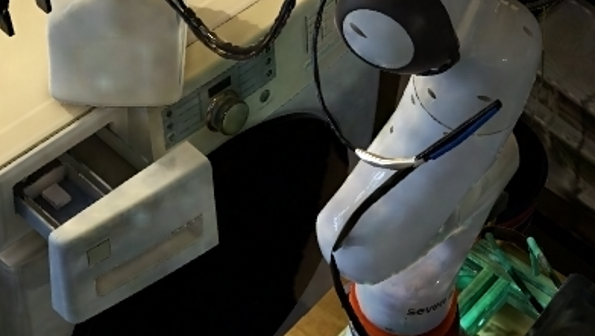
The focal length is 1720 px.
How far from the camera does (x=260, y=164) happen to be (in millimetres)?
2344

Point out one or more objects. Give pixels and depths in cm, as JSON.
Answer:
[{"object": "thin green rod", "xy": [532, 245], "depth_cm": 205.3}, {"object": "detergent drawer", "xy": [152, 219], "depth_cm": 206.9}, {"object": "washer dial", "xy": [231, 123], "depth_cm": 223.5}]

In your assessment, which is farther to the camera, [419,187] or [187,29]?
[187,29]

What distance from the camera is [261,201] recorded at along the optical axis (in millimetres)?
2403

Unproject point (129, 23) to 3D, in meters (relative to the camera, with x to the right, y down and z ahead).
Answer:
(-0.197, -0.169, 2.009)

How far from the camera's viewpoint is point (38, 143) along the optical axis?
208.8 centimetres

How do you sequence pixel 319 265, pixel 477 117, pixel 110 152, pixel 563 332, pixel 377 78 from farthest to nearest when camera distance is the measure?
pixel 319 265 → pixel 377 78 → pixel 110 152 → pixel 563 332 → pixel 477 117

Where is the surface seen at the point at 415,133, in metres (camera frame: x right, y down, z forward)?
(0.113, -0.033, 1.647)

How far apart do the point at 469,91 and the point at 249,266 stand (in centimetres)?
97.8

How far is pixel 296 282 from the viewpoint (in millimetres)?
2680

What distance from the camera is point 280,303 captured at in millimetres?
2676

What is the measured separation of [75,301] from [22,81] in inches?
11.66

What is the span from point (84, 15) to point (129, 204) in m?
0.229

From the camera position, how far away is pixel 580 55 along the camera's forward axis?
2909 millimetres

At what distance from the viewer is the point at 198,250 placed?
216.4 centimetres

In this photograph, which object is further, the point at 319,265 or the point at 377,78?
the point at 319,265

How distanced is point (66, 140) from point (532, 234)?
1.483 metres

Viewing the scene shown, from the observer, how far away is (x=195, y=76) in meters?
2.181
